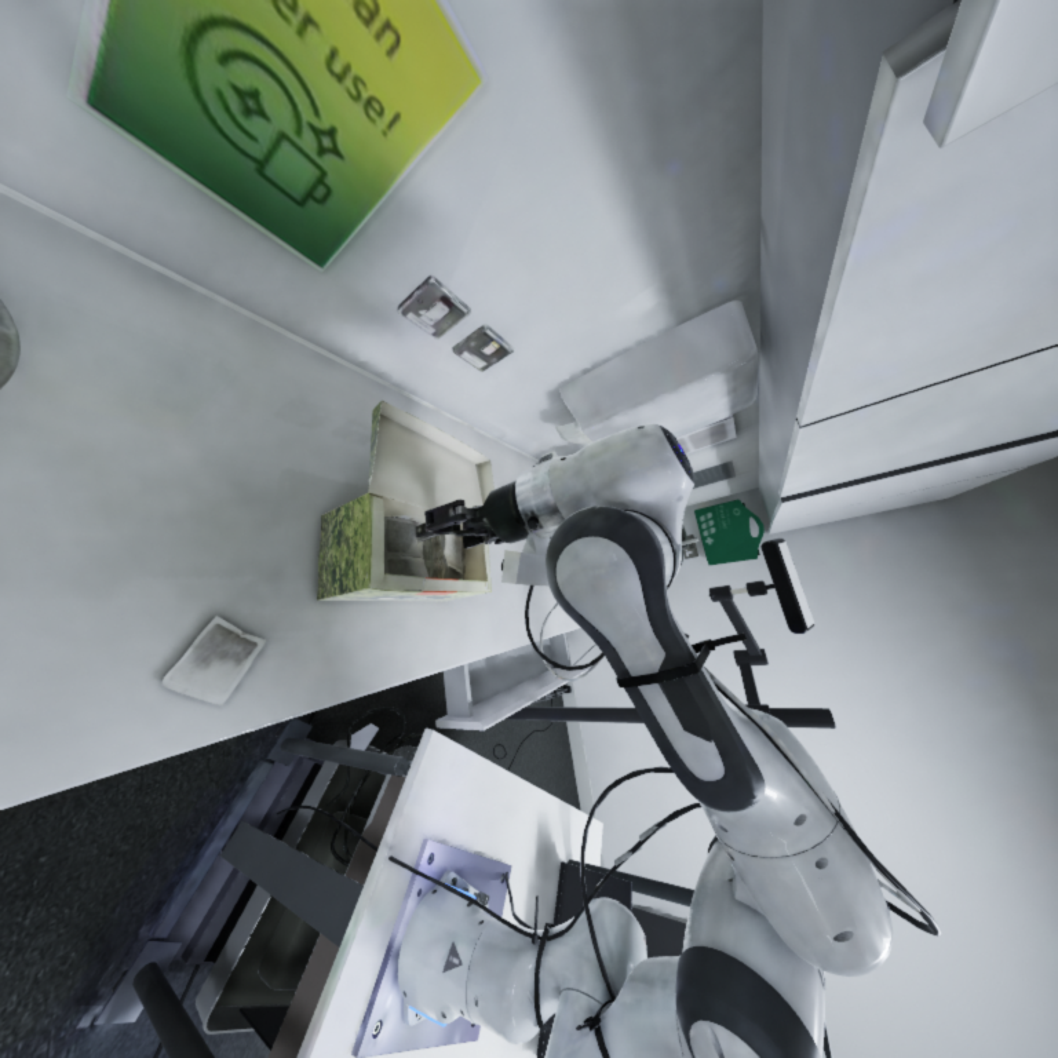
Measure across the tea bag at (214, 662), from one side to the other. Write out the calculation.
Physical span ≈ 6.4 cm
Edges: (190, 646), (239, 680)
Apparent span = √((239 - 190)² + (680 - 646)²) = 60 px
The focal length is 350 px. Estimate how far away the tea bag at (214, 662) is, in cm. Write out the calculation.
Depth = focal length · physical span / apparent span = 350 · 6.4 / 60 = 37.3 cm
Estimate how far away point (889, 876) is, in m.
0.259
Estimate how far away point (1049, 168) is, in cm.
20.6
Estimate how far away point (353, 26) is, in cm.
29.2
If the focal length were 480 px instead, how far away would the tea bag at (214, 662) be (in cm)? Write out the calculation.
Depth = focal length · physical span / apparent span = 480 · 6.4 / 60 = 51.2 cm
